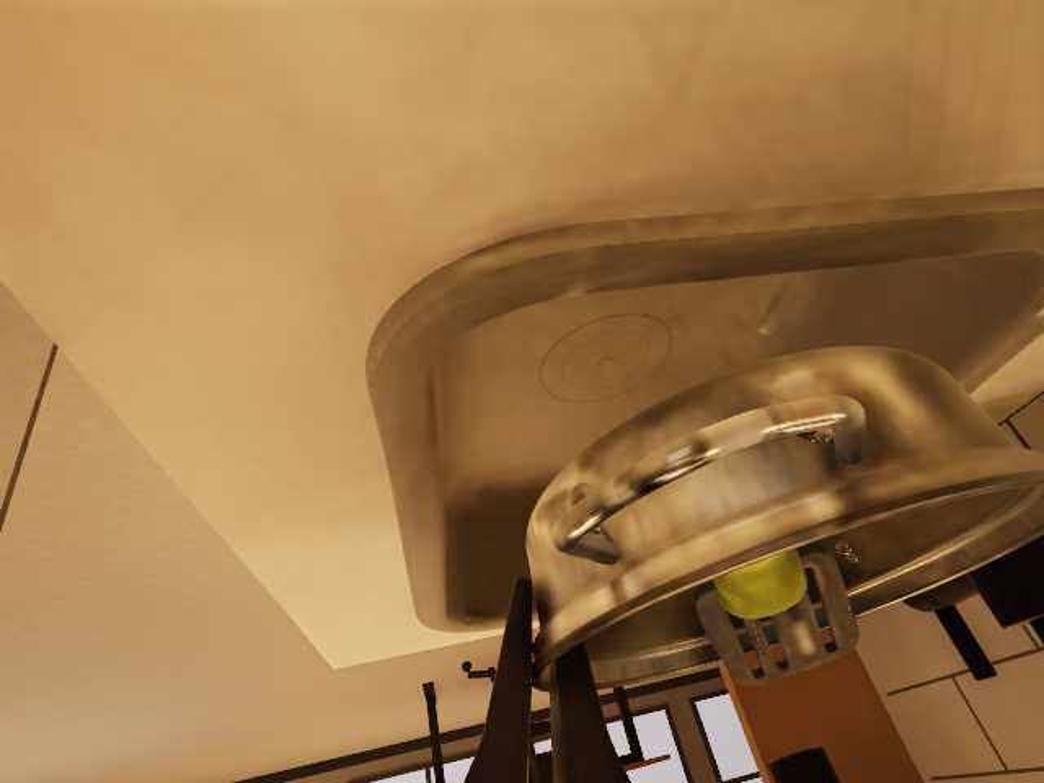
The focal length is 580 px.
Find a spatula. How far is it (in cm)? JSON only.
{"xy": [801, 651], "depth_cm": 14.5}
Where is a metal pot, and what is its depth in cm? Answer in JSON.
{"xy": [883, 429], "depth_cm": 8.0}
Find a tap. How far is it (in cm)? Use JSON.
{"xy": [966, 651], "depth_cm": 21.9}
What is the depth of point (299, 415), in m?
0.127
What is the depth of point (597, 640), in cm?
13.7
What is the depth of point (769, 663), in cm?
14.6
